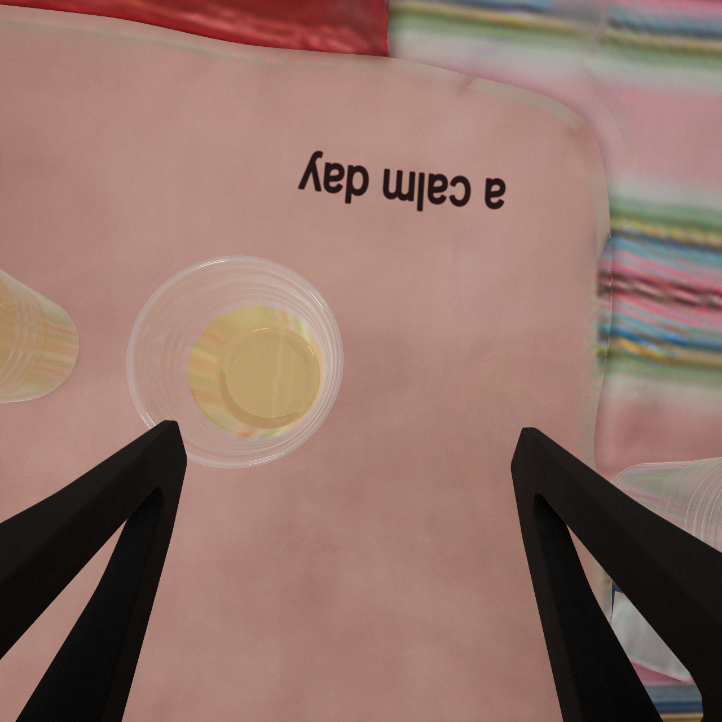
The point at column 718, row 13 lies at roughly 10in from the camera.
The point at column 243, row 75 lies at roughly 9in from the camera.
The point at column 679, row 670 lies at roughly 8in from the camera.
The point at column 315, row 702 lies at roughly 8in from the camera.
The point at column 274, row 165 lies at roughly 9in from the camera.
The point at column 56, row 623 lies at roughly 8in from the camera.
